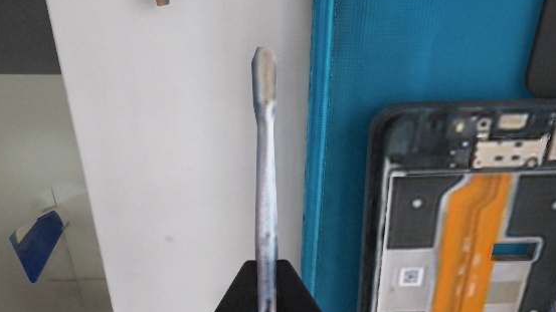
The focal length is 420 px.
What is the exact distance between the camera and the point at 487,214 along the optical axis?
0.141m

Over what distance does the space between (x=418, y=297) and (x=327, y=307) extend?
34 millimetres

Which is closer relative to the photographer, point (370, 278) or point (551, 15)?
point (551, 15)

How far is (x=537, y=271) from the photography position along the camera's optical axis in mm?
153

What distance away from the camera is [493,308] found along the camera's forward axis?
0.160m

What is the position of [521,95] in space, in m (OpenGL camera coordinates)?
(0.073, 0.018, -0.128)

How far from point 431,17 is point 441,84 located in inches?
0.79

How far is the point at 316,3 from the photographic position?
11.0 cm

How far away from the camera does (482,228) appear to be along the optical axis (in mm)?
144

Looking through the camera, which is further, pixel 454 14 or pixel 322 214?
pixel 322 214

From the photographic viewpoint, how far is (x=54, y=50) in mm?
658

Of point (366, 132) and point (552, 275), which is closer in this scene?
point (366, 132)

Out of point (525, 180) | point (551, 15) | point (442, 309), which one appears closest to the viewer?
point (551, 15)

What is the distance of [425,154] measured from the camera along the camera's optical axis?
12.7 centimetres

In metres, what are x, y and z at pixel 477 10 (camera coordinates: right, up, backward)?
(0.055, 0.040, -0.116)

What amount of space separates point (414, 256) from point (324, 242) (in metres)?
0.032

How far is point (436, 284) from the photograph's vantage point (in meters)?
0.154

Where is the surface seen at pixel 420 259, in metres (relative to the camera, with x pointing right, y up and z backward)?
(0.050, -0.036, -0.148)

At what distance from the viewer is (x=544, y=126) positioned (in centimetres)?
12.5

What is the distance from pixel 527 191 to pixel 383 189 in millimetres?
48

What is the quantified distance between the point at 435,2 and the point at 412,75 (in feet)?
0.067

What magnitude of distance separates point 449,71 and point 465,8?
1.8cm

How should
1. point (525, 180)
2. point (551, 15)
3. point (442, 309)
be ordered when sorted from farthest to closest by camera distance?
point (442, 309)
point (525, 180)
point (551, 15)
